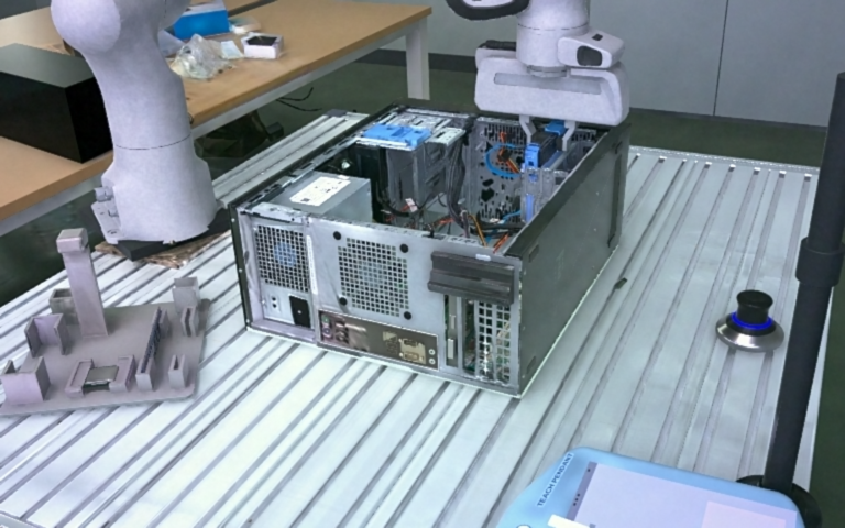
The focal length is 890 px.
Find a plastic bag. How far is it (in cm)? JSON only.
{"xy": [207, 56], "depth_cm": 233.2}
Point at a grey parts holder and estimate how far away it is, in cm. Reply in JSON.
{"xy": [99, 337], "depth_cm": 109.9}
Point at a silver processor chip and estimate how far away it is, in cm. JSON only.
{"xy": [96, 374], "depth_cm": 100.3}
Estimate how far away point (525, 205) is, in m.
1.17
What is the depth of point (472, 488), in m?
0.84
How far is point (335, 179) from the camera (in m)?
1.12
